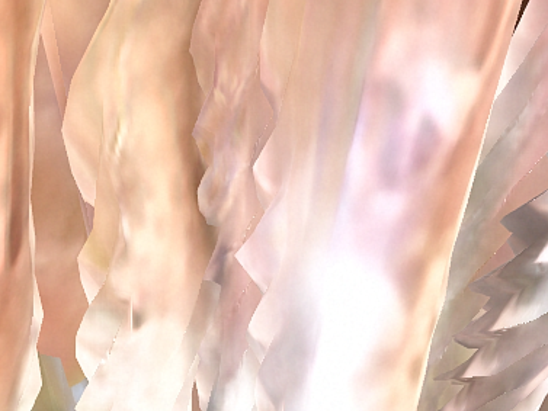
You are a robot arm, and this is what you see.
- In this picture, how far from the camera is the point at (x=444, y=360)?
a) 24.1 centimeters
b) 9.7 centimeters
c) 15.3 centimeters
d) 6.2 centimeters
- b
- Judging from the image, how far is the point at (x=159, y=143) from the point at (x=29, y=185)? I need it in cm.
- 1.5 centimeters
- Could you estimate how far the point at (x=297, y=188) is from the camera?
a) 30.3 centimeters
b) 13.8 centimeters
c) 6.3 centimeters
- c
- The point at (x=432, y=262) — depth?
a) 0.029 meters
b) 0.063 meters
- b
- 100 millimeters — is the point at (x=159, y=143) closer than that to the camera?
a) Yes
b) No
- a
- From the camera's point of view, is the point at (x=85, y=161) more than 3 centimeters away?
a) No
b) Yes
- b
